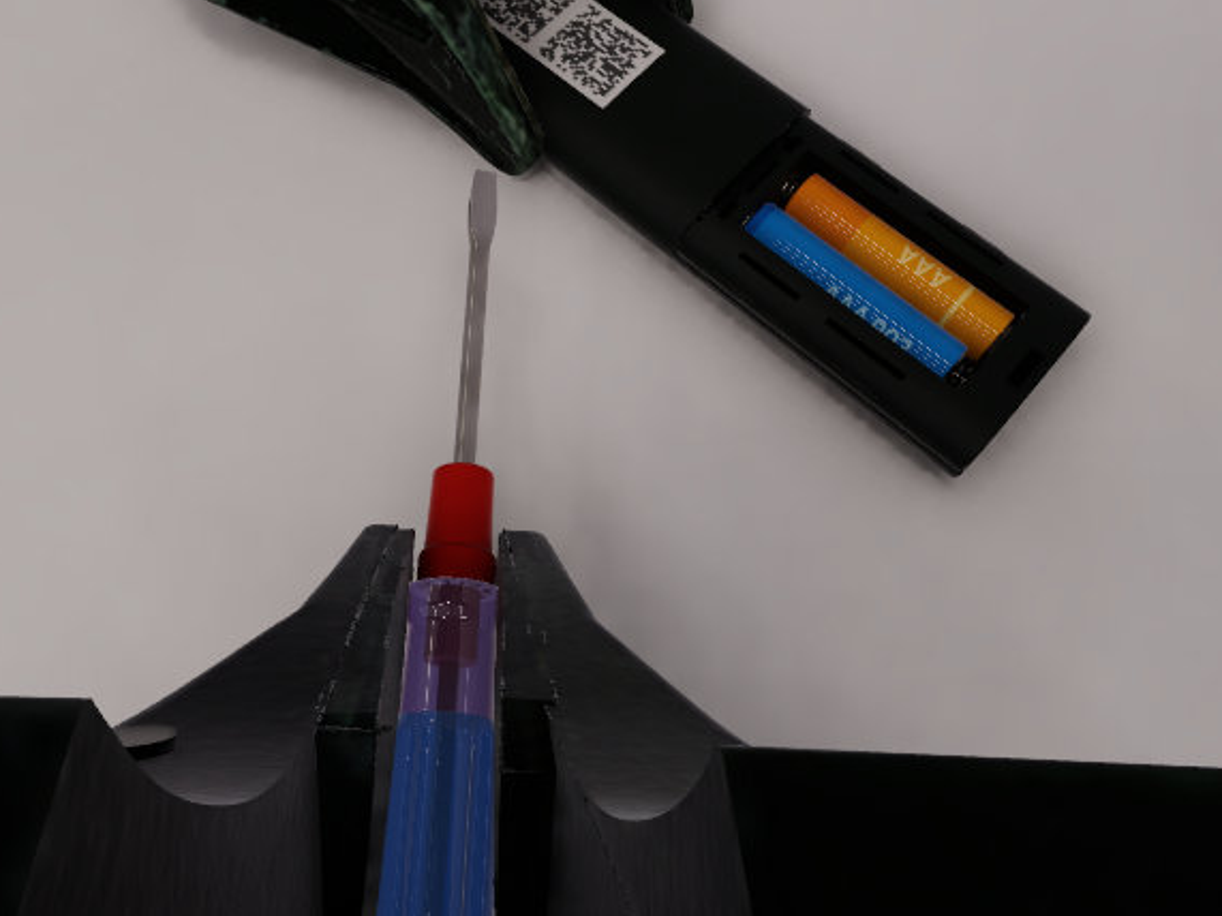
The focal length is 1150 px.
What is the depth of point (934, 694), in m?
0.18
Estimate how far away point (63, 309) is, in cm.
21.6
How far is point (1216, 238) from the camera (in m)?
0.22
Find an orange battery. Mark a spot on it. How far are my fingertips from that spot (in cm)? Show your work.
Where the fingertips would meet: at (456, 523), depth ≈ 14.2 cm
Orange battery: at (902, 268), depth ≈ 20.1 cm
Ahead = object depth − fingertip depth = 20.1 − 14.2 = 5.9 cm
Right of the fingertips ≈ 7.5 cm
Down from the fingertips ≈ -3.5 cm
Total distance = √(ahead² + right² + down²) = √(5.9² + 7.5² + (-3.5)²) = 10.2 cm
